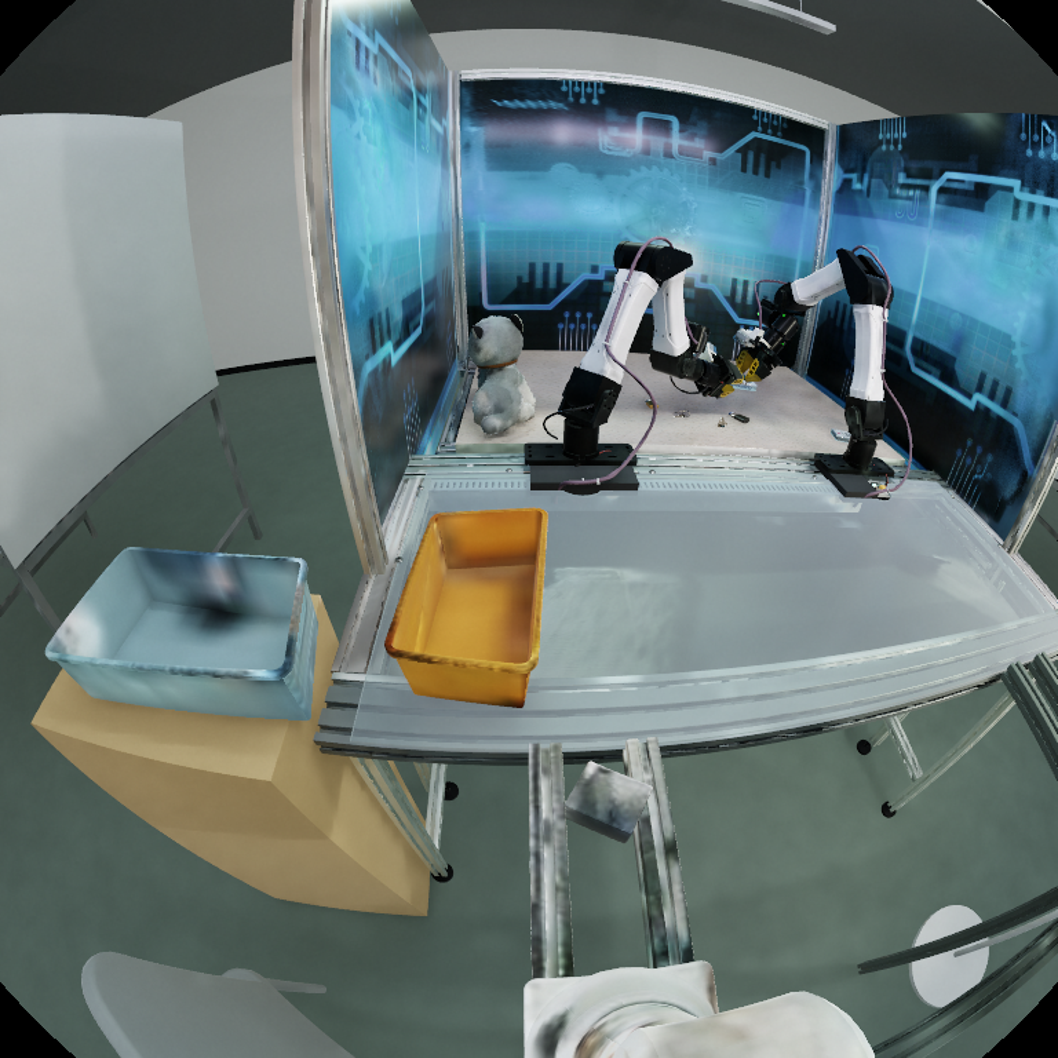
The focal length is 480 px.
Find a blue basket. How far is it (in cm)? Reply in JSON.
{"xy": [199, 633], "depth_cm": 46.2}
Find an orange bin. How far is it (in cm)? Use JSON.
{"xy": [466, 571], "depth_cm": 61.8}
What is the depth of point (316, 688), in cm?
46.2
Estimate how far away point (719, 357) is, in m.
0.987
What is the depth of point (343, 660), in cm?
51.0
